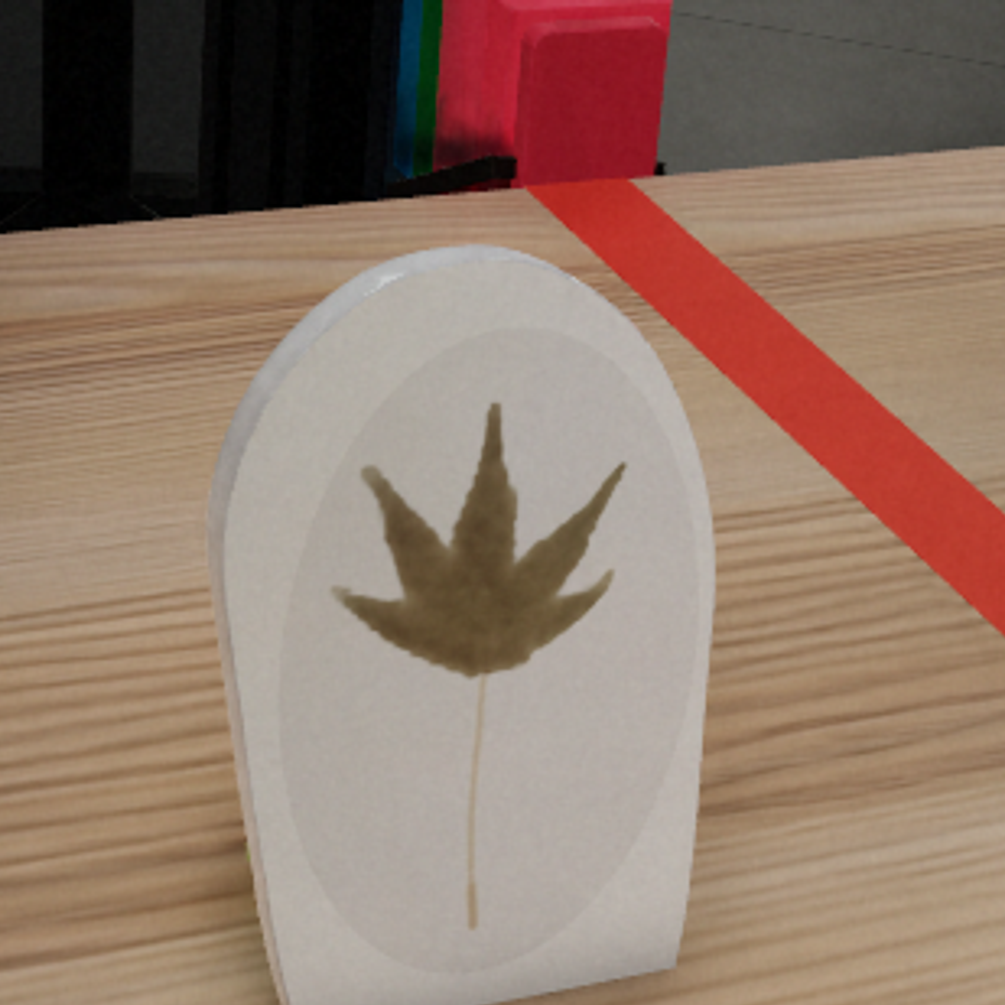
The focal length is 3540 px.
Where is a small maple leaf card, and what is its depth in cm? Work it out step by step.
Position in the image: (453, 580)
Endpoints: (221, 665), (714, 596)
Apparent size = √((714 - 221)² + (665 - 596)²) = 498 px
True size ≈ 5.8 cm
Distance from the camera = focal length × true size / apparent size = 3540 × 5.8 / 498 = 41.2 cm
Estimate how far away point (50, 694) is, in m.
0.458
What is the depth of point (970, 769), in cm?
47.2
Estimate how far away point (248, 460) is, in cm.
36.4
